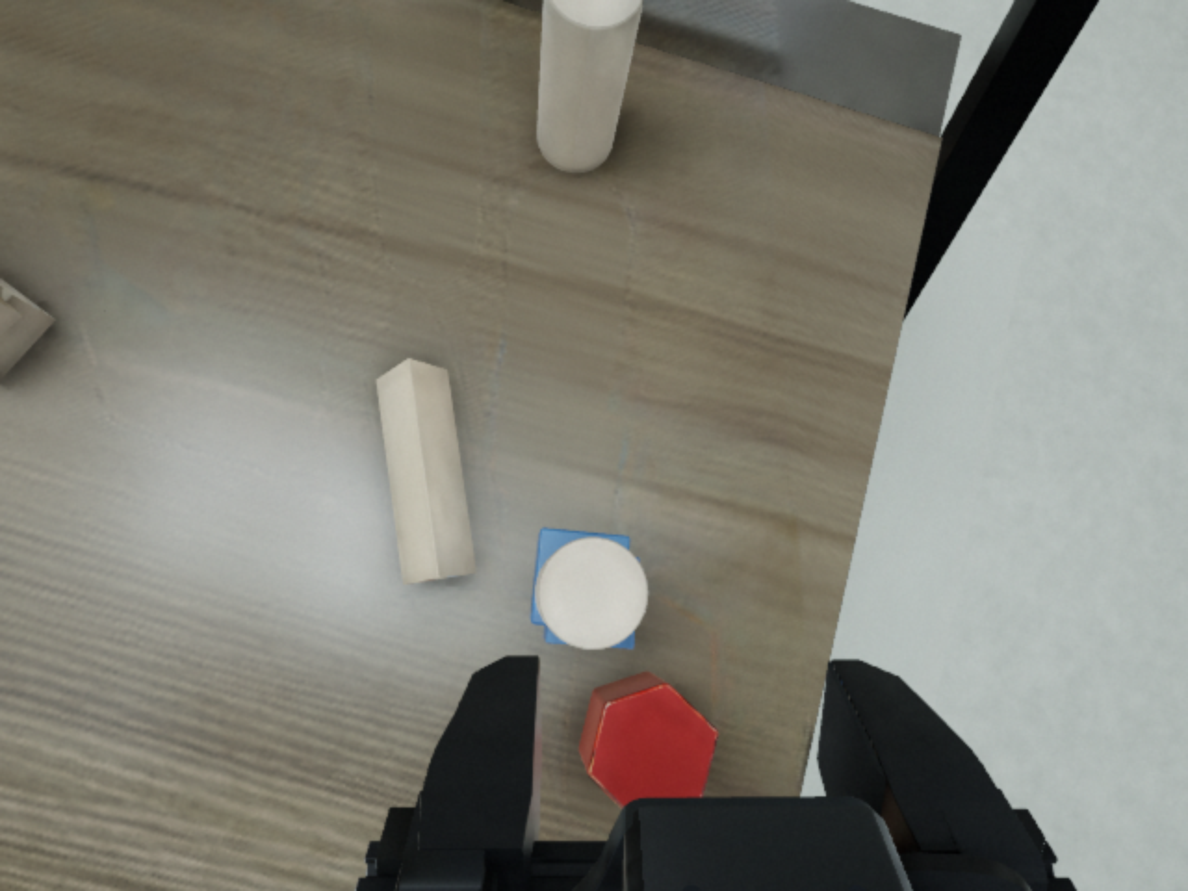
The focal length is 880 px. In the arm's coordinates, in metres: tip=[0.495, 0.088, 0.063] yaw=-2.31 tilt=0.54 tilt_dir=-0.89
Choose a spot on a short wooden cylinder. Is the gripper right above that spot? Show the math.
Short wooden cylinder: pixel (594, 609)
Where the gripper would land: (604, 651)
Gap right in the picture ≈ -0.011 m
Gap up in the picture ≈ 0.017 m
Picture right, in the arm's axes = (cos(yaw), sin(yaw)) = (cos(-2.31), sin(-2.31)) = (-0.674, -0.739)
Picture up, in the arm's axes = (-sin(yaw), cos(yaw)) = (0.739, -0.674)
Move = gap right · picture right + gap up · picture up = -0.011 · (-0.674, -0.739) + 0.017 · (0.739, -0.674) = (0.020, -0.003) m
New position = tip + move = (0.495, 0.088) + (0.020, -0.003) = (0.515, 0.085) m
Distance to move = √(0.020² + (-0.003)²) = 0.02022 m
Lined up (within 0.02 m)? 0.02022 ≥ 0.02, so no
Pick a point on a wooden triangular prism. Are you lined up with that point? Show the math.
Wooden triangular prism: pixel (422, 492)
Where the gripper would land: (604, 651)
Gap right in the picture ≈ -0.063 m
Gap up in the picture ≈ 0.055 m
Picture right, in the arm's axes = (cos(yaw), sin(yaw)) = (cos(-2.31), sin(-2.31)) = (-0.674, -0.739)
Picture up, in the arm's axes = (-sin(yaw), cos(yaw)) = (0.739, -0.674)
Move = gap right · picture right + gap up · picture up = -0.063 · (-0.674, -0.739) + 0.055 · (0.739, -0.674) = (0.083, 0.009) m
New position = tip + move = (0.495, 0.088) + (0.083, 0.009) = (0.578, 0.097) m
Distance to move = √(0.083² + 0.009²) = 0.083 m
Lined up (within 0.02 m)? 0.083 ≥ 0.02, so no
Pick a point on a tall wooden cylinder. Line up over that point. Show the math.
Tall wooden cylinder: pixel (596, 65)
Where the gripper would land: (604, 651)
Gap right in the picture ≈ -0.009 m
Gap up in the picture ≈ 0.182 m
Picture right, in the arm's axes = (cos(yaw), sin(yaw)) = (cos(-2.31), sin(-2.31)) = (-0.674, -0.739)
Picture up, in the arm's axes = (-sin(yaw), cos(yaw)) = (0.739, -0.674)
Move = gap right · picture right + gap up · picture up = -0.009 · (-0.674, -0.739) + 0.182 · (0.739, -0.674) = (0.141, -0.116) m
New position = tip + move = (0.495, 0.088) + (0.141, -0.116) = (0.636, -0.028) m
Distance to move = √(0.141² + (-0.116)²) = 0.183 m
Lined up before moving (within 0.02 m)? 0.183 ≥ 0.02, so no
